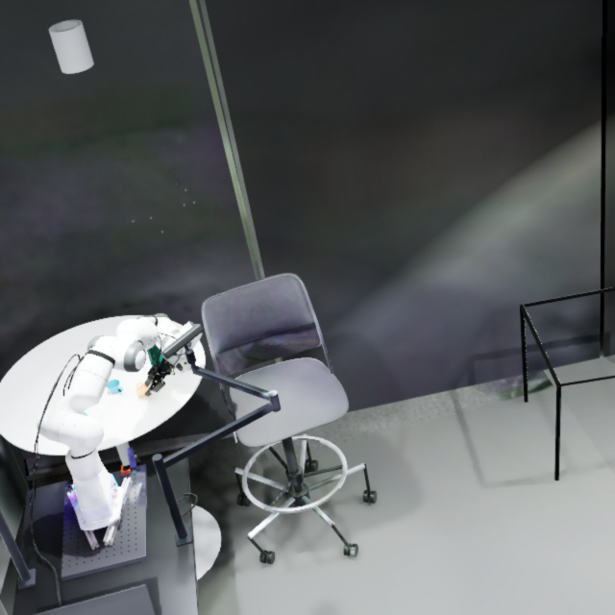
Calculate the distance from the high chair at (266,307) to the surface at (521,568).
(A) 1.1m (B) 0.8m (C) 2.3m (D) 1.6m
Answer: D
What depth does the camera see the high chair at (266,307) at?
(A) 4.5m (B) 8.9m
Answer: A
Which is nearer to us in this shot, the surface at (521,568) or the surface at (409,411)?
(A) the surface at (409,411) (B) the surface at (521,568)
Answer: B
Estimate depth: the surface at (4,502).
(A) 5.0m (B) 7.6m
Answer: A
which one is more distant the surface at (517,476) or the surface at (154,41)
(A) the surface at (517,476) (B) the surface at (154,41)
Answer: A
